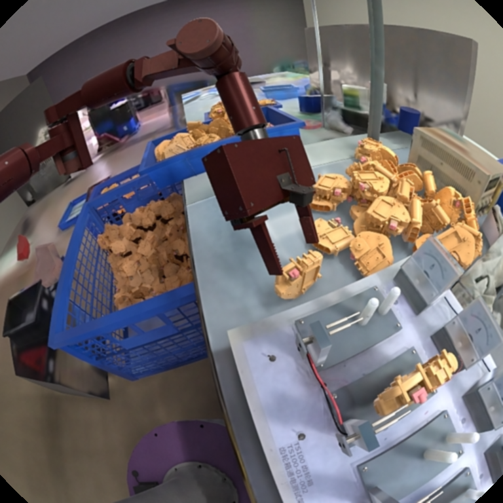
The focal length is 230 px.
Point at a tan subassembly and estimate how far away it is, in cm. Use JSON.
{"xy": [295, 279], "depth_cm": 33.0}
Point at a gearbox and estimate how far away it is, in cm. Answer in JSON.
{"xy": [415, 221], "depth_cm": 33.7}
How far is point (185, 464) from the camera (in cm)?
48.9
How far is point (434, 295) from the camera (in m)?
0.211
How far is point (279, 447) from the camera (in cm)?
18.2
